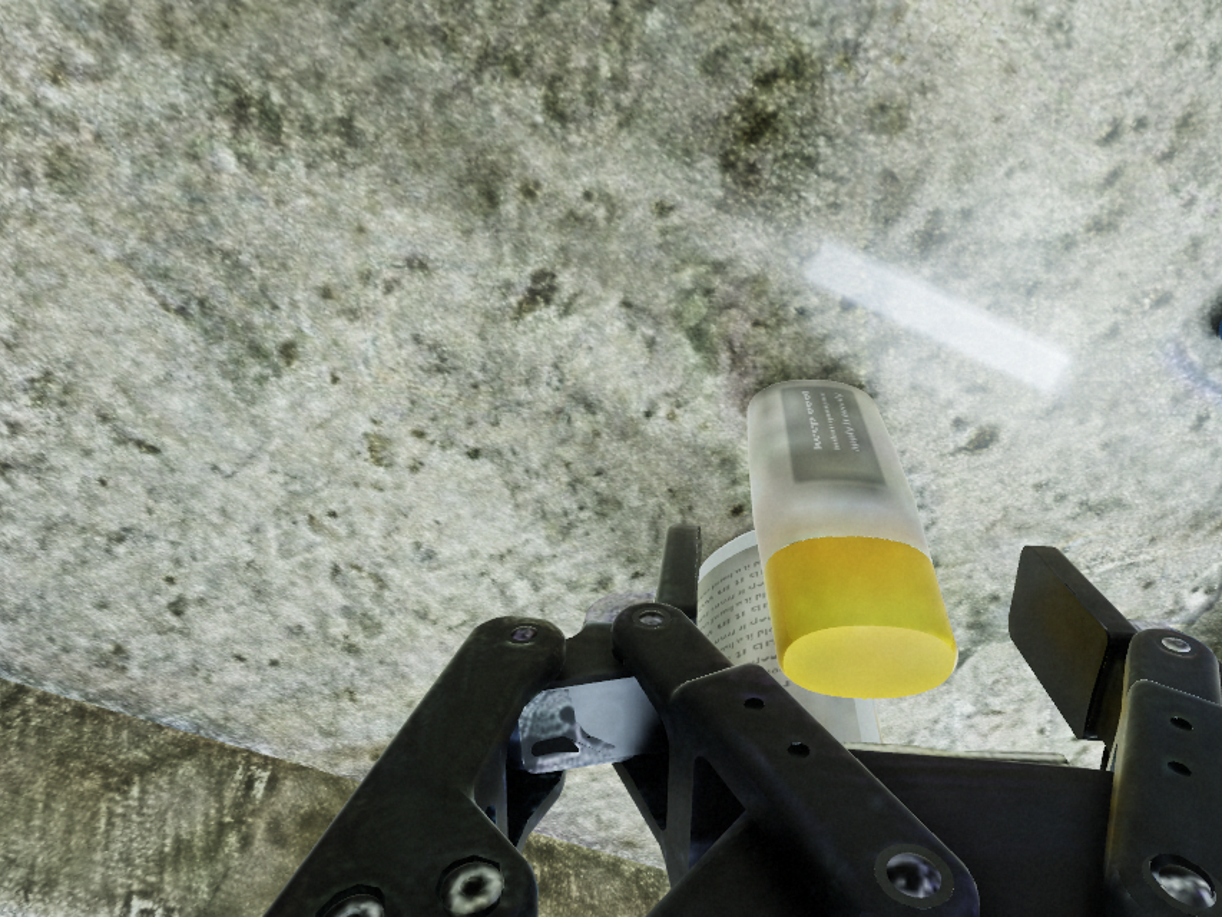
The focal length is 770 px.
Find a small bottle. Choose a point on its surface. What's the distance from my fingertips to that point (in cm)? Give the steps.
Where the fingertips would meet: at (852, 558), depth ≈ 17.1 cm
Small bottle: at (835, 480), depth ≈ 18.9 cm
Ahead = object depth − fingertip depth = 18.9 − 17.1 = 1.8 cm
Right of the fingertips ≈ -0.1 cm
Down from the fingertips ≈ -1.7 cm
Straight-line distance = √(ahead² + right² + down²) = √(1.8² + (-0.1)² + (-1.7)²) = 2.5 cm
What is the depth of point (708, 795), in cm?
9.7
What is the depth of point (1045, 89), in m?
0.202
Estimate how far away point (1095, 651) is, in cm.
13.1
